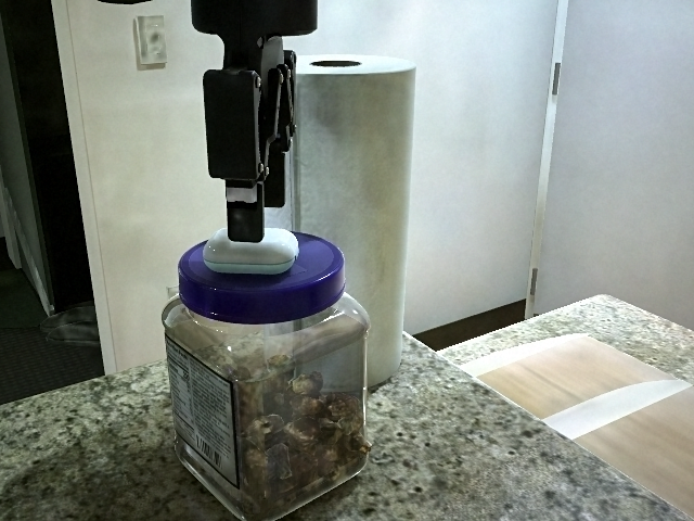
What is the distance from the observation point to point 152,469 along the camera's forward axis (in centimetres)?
55.4

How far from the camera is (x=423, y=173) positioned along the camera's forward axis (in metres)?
2.38

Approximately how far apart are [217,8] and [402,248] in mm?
301

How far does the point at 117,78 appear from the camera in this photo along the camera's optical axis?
5.718ft

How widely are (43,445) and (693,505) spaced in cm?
56.2

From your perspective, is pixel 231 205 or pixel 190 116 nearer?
pixel 231 205

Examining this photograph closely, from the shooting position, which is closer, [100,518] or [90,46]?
[100,518]

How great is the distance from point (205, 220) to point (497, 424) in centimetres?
149.9

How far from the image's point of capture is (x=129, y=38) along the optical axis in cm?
172.8

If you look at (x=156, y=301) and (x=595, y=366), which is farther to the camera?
(x=156, y=301)

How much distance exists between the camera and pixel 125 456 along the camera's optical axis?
569 mm

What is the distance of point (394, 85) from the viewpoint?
569 mm

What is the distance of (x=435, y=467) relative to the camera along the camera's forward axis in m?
0.56

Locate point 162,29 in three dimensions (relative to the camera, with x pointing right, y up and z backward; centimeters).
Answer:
(-45.2, 56.3, -175.5)

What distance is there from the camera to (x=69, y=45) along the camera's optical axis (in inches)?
65.98

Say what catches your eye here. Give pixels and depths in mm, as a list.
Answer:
- white case (219, 254): 458 mm
- clear container (309, 379): 477 mm

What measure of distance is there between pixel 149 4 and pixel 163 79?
0.587ft

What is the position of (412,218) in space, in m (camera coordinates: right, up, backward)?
(0.218, 0.139, -2.416)
